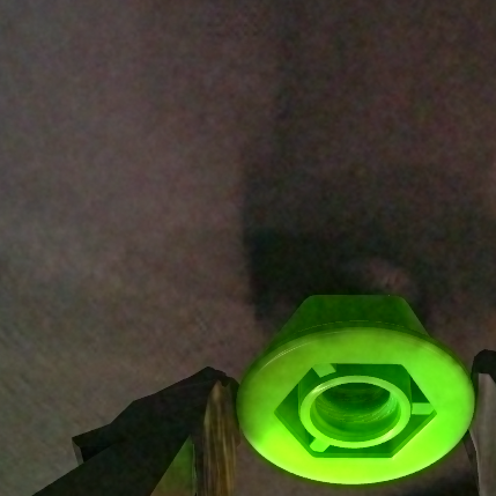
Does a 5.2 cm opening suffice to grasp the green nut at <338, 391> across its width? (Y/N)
Y
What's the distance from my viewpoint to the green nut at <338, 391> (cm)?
13.8
